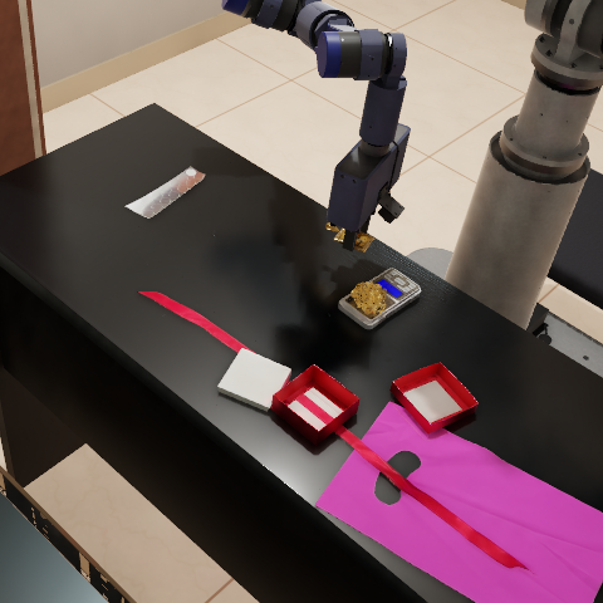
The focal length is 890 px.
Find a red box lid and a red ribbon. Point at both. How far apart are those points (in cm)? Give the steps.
Red box lid: pixel (421, 396), depth ≈ 113.8 cm
Red ribbon: pixel (202, 322), depth ≈ 120.3 cm
Difference in the image plane ≈ 30.0 cm
Depth difference = 120.3 − 113.8 = 6.5 cm
Straight-line distance = √(difference in the image plane² + depth difference²) = √(30.0² + 6.5²) = 30.7 cm
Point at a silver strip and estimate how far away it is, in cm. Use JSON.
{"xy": [181, 186], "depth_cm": 141.7}
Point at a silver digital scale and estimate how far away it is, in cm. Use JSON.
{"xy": [401, 284], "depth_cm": 126.4}
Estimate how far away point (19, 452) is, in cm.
177.1
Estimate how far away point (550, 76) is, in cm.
127.4
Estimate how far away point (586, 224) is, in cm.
190.6
